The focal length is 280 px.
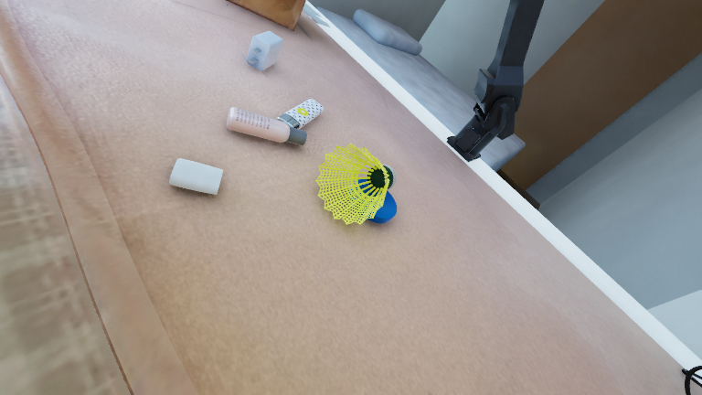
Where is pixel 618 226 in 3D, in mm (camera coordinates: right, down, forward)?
(1200, 129, 1266)

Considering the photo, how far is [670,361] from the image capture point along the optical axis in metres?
0.400

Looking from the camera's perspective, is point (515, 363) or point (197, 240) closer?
point (197, 240)

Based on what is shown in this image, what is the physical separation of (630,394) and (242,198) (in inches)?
17.22

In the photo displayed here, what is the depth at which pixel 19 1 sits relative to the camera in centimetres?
23.6

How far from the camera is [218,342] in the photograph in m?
0.146

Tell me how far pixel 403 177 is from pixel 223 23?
343 mm

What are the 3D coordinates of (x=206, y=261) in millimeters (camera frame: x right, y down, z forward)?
(-87, 39, 170)

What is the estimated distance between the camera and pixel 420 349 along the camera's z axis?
0.204m

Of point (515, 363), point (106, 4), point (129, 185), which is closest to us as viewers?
point (129, 185)

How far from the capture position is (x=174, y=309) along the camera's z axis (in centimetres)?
14.6

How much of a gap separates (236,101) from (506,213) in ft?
1.421

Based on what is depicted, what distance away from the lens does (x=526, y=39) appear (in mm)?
426

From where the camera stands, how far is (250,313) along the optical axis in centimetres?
16.3

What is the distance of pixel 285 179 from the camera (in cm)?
25.3

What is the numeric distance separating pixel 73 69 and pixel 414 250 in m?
0.320

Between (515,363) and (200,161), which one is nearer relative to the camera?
(200,161)
